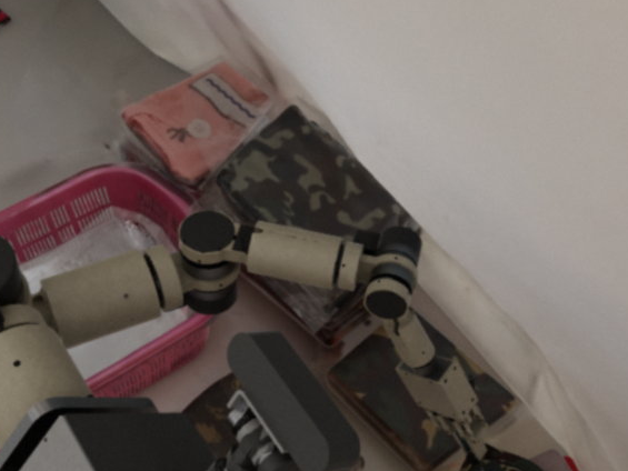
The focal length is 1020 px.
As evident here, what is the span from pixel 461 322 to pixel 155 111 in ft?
2.133

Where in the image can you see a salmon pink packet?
[187, 136]

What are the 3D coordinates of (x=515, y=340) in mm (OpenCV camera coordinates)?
(310, 162, 1588)

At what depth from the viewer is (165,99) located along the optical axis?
1820 millimetres

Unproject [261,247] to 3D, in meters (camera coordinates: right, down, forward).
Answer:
(-0.067, 0.015, 1.307)

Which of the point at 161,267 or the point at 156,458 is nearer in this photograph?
the point at 156,458

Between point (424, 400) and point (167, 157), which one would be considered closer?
point (424, 400)

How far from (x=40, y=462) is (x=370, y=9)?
0.554 meters

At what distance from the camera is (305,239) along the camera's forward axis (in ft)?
4.300

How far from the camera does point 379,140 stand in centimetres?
110.3

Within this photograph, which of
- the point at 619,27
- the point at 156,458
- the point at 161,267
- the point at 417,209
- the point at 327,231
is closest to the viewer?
the point at 619,27

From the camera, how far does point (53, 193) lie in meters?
1.701

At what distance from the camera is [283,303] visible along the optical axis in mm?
1738

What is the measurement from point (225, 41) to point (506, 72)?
1078mm

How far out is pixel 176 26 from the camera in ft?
6.549

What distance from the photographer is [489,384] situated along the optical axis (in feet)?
5.347

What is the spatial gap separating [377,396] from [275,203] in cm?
34.4

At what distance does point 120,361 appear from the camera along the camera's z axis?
150.4cm
